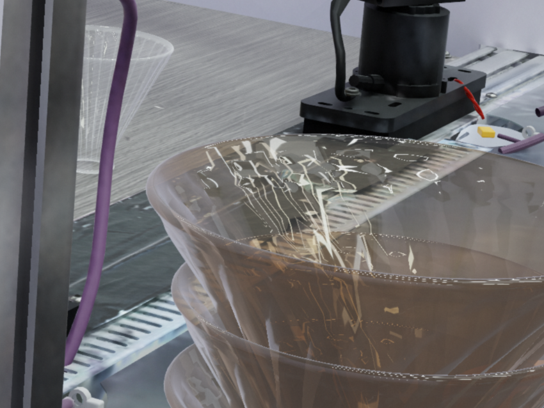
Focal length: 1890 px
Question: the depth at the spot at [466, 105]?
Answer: 4.7 feet

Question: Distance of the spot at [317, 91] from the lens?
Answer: 4.8 feet

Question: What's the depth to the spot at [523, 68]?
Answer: 5.3 feet

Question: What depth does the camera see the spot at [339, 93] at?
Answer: 4.2 feet

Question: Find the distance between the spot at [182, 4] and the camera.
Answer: 5.7 feet

